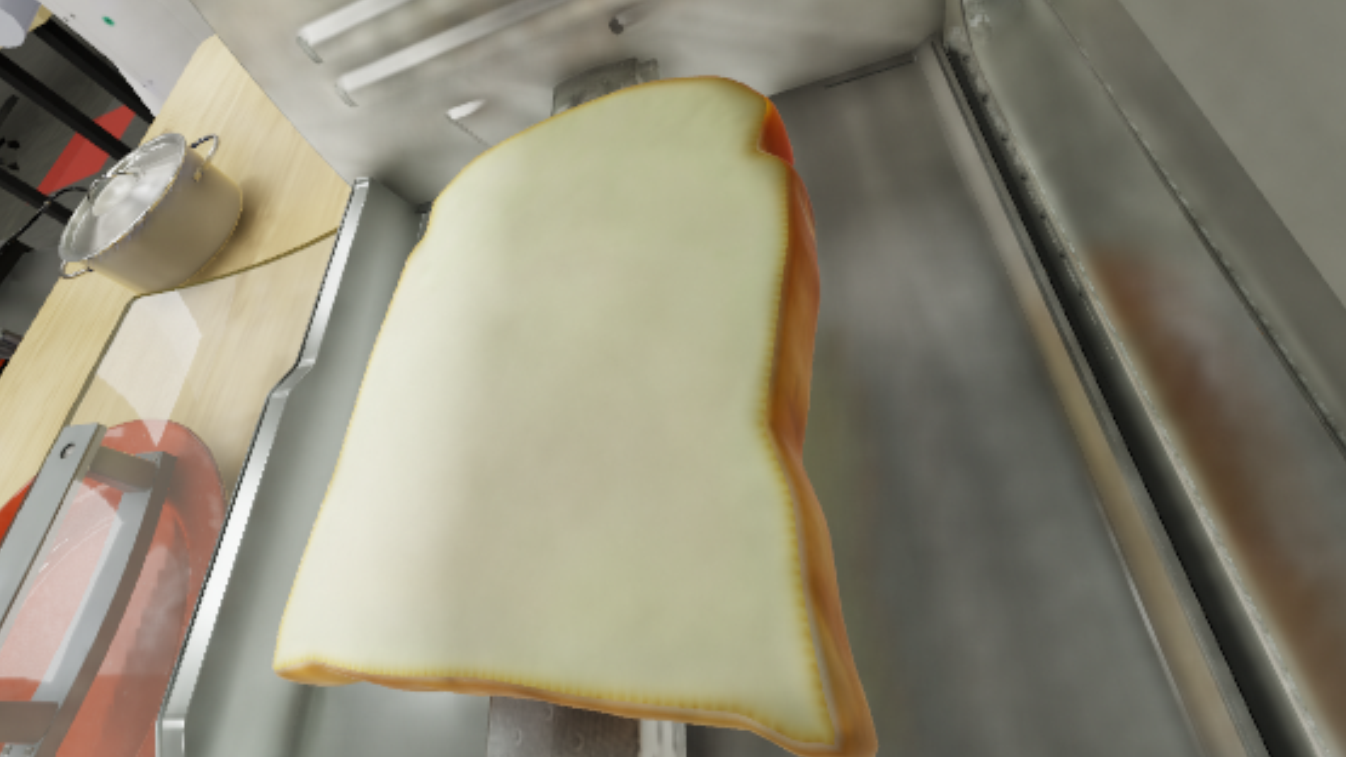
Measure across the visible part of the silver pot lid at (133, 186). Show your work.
Physical span ~ 12.3 cm
Edge pixels: (58, 252), (186, 142)
Span in pixels = sqrt((186 - 58)**2 + (252 - 142)**2) = 169 px
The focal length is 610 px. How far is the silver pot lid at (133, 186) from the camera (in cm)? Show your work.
Depth = focal length * physical span / span in pixels = 610 * 12.3 / 169 = 44.4 cm
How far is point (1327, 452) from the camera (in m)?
0.086
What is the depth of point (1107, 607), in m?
0.105
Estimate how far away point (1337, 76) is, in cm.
7.7
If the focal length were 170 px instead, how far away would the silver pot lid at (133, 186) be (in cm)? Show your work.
Depth = focal length * physical span / span in pixels = 170 * 12.3 / 169 = 12.4 cm
